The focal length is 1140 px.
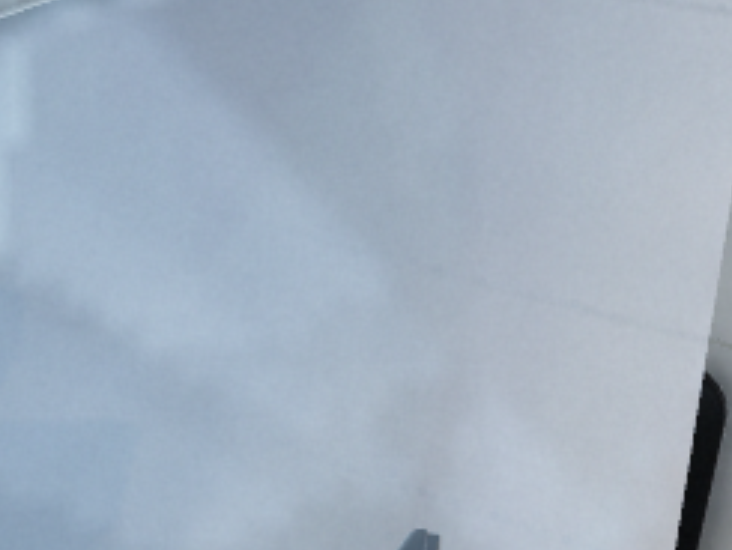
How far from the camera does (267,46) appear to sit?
0.10m

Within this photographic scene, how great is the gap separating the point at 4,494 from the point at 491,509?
10.4 cm

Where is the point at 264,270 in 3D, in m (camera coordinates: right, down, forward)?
(-0.009, 0.000, 0.103)

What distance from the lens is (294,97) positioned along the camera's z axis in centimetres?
10.1

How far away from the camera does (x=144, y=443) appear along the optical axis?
0.308ft

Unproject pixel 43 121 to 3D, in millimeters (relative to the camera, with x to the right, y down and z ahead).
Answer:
(-21, -10, 77)

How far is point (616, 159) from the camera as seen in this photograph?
0.612 feet

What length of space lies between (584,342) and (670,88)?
0.05m

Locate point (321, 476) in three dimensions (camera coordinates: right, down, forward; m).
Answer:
(-0.005, 0.022, 0.122)

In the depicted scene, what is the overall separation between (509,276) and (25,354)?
0.09 meters

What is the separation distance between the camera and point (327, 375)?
0.386ft

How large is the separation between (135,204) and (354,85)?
3.0 centimetres

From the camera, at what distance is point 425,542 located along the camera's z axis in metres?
0.10

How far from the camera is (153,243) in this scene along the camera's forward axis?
8.9 cm

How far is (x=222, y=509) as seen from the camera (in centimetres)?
10.6

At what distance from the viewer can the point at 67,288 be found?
0.270 ft
